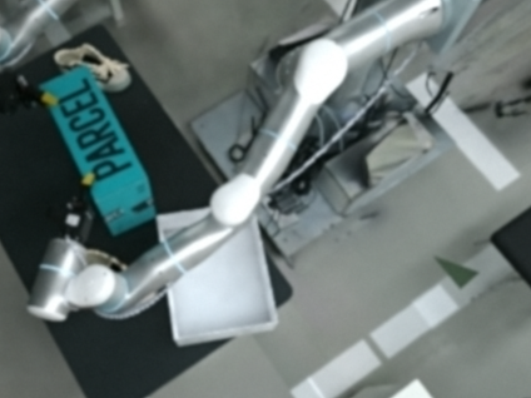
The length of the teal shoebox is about 0.48 m.
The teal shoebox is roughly 0.15 m across.
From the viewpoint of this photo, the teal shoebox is 1.50 m away.
